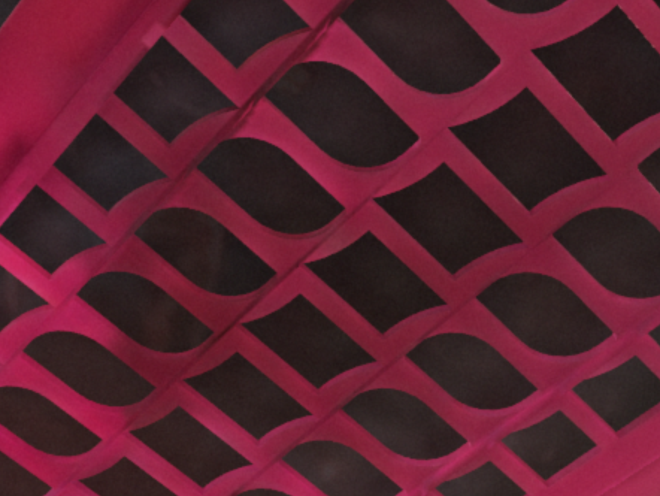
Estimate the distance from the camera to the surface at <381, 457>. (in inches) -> 12.8 in.
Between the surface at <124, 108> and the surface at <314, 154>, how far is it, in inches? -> 2.2 in.
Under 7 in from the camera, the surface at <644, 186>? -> No.
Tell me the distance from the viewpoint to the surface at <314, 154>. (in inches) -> 11.1 in.
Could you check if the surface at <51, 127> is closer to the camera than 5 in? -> No.
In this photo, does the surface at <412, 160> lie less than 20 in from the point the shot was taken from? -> Yes.
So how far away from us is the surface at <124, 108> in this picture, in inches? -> 11.0 in.
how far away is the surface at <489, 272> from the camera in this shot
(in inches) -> 11.7 in.
